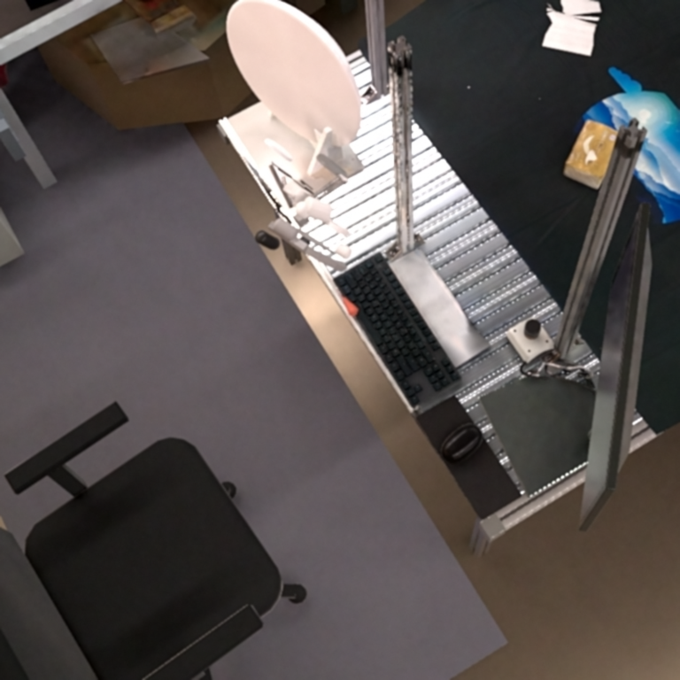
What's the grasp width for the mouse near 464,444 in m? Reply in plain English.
A gripper closing on the mouse near 464,444 needs an opening of about 0.06 m.

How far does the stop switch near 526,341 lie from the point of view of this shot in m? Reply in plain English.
The z-distance from the camera to the stop switch near 526,341 is 2.30 m.

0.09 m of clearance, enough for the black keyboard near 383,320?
no

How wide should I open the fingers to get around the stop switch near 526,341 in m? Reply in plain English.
The stop switch near 526,341 has a width of 0.08 m.

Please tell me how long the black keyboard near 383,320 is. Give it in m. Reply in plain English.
Judging from the image, the black keyboard near 383,320 is about 0.36 m long.

